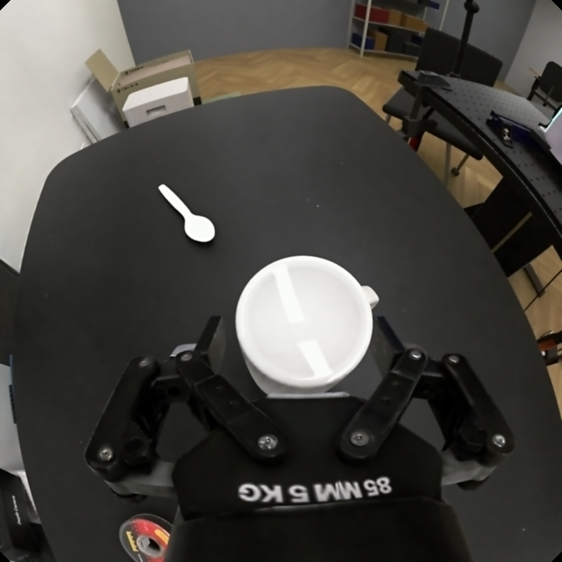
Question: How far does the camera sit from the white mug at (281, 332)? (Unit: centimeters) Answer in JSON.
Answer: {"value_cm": 12.7}

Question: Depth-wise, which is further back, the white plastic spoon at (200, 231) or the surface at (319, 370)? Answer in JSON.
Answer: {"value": "white plastic spoon at (200, 231)"}

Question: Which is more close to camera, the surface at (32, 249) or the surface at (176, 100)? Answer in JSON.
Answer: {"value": "surface at (32, 249)"}

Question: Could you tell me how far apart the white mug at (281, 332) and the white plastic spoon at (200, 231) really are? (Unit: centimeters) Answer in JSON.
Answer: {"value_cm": 22.1}

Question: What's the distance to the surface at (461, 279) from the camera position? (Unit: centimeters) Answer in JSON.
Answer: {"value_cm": 28.0}

